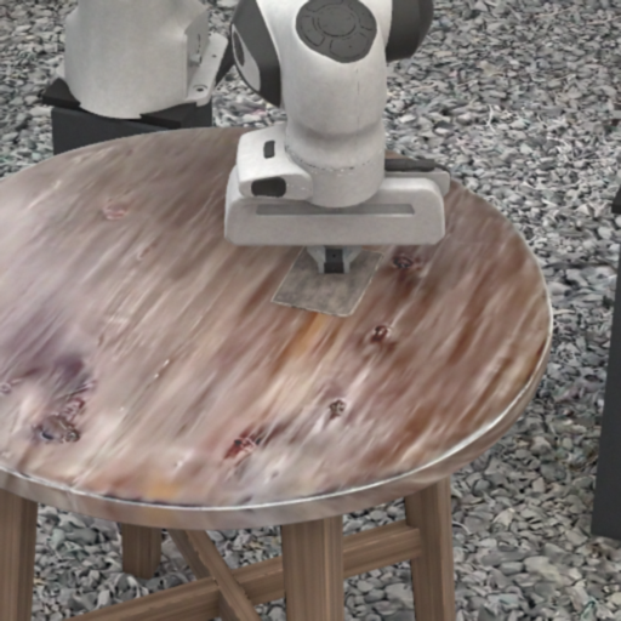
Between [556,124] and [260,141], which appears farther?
[556,124]

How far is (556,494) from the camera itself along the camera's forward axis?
2.708m

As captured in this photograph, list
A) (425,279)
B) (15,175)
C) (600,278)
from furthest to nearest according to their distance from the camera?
1. (600,278)
2. (15,175)
3. (425,279)

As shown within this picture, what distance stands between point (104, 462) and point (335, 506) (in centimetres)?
19.5

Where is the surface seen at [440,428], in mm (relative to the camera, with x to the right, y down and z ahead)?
(111, 101, 1938)

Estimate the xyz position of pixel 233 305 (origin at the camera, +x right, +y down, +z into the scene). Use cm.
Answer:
(-7.0, -0.5, 207.9)

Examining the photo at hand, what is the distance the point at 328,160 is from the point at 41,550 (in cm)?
83.0

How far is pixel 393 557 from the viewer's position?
7.770 feet

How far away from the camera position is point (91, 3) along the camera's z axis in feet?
8.185

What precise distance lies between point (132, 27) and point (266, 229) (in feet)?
1.710

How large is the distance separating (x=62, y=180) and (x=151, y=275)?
199 millimetres

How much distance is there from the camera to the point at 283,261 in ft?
7.014

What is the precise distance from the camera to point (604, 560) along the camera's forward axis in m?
2.608

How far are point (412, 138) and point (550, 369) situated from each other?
639mm

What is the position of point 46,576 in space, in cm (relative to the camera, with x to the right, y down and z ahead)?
(-29.9, 30.2, 257.9)

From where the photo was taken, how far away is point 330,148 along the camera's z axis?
1.957 metres

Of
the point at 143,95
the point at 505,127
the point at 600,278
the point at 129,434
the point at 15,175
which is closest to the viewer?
the point at 129,434

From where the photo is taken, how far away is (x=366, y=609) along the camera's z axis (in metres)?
2.535

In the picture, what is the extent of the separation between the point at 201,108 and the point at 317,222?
2.013 ft

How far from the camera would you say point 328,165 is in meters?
1.967

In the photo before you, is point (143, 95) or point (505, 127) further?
point (505, 127)

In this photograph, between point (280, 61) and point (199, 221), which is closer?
point (280, 61)

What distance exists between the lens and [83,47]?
8.327ft
